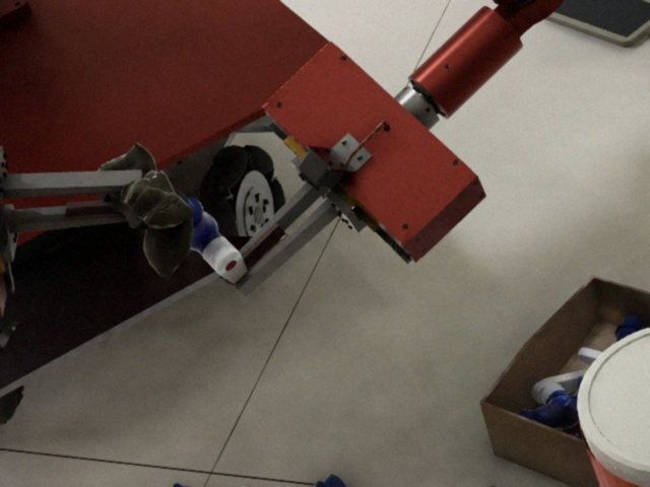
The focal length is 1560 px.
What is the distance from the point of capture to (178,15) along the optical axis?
1543mm

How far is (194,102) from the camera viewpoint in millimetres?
1413

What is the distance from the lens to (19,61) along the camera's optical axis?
5.111ft

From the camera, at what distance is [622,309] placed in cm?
141.1

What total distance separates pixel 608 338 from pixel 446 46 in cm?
39.0

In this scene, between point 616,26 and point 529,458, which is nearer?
point 529,458

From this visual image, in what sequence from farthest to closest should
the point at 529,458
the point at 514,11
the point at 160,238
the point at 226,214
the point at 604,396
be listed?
1. the point at 226,214
2. the point at 529,458
3. the point at 514,11
4. the point at 160,238
5. the point at 604,396

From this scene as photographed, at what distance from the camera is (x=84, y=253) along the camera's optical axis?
1515mm

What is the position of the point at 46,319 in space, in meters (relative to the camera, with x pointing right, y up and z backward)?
(-0.260, -0.071, -1.453)

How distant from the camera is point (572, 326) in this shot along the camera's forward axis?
1.404 meters

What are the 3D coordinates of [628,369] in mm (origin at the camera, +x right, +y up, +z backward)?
(170, -71, -873)

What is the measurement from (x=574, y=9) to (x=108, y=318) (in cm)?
72.3

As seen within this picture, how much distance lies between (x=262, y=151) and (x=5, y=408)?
1.179ft

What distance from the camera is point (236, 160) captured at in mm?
1527

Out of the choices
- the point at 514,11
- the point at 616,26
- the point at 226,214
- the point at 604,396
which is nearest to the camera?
the point at 604,396

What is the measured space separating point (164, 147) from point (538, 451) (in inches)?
16.46

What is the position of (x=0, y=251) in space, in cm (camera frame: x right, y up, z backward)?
(-21.8, -0.5, -104.5)

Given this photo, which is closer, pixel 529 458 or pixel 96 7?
pixel 529 458

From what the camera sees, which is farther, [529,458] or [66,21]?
[66,21]

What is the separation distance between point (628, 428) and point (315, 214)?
0.373 meters

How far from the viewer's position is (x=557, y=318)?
1382 millimetres

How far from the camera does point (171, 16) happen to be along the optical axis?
1.545 meters

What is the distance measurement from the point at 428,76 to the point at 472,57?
0.117 feet
